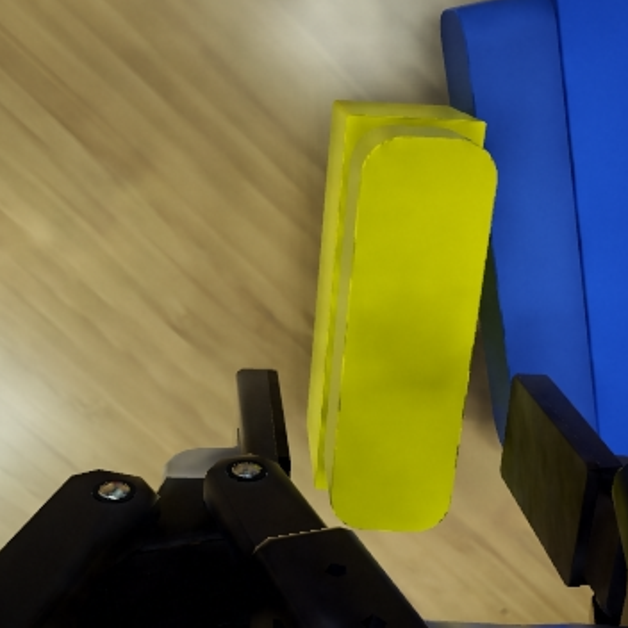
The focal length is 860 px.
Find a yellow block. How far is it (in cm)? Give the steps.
Position in the image: (380, 396)
Edge pixels: (382, 531), (418, 103)
Apparent span = √((418 - 382)² + (531 - 103)²) = 430 px
Real span ≈ 9.9 cm
Distance = focal length · real span / apparent span = 860 · 9.9 / 430 = 19.8 cm
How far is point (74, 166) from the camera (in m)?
0.236
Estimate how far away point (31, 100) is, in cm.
23.0
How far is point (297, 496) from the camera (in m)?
0.114
